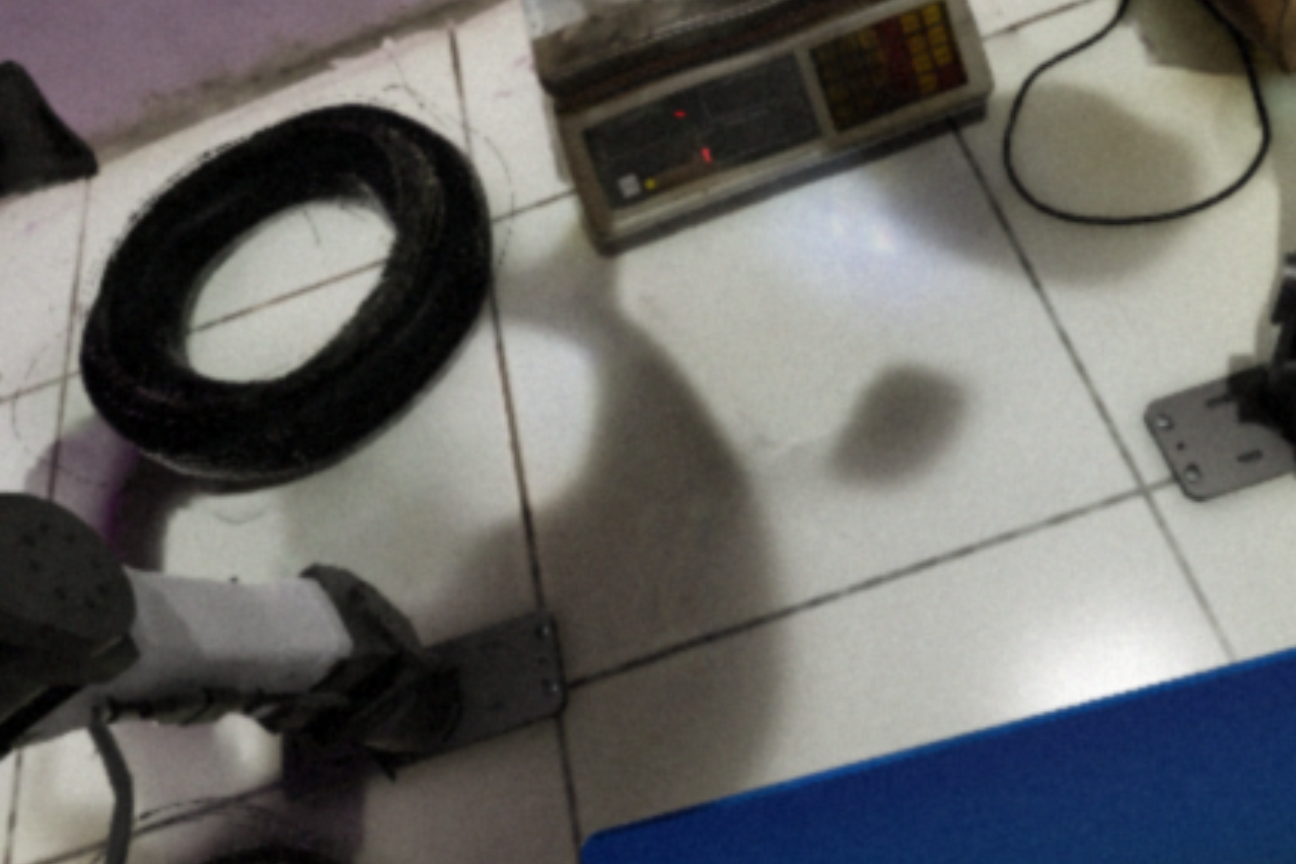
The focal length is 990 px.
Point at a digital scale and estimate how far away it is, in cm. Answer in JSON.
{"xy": [801, 65], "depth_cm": 77.8}
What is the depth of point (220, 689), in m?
0.44
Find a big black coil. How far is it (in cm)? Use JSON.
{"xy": [390, 363], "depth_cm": 76.2}
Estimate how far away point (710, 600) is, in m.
0.67
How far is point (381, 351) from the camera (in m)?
0.76
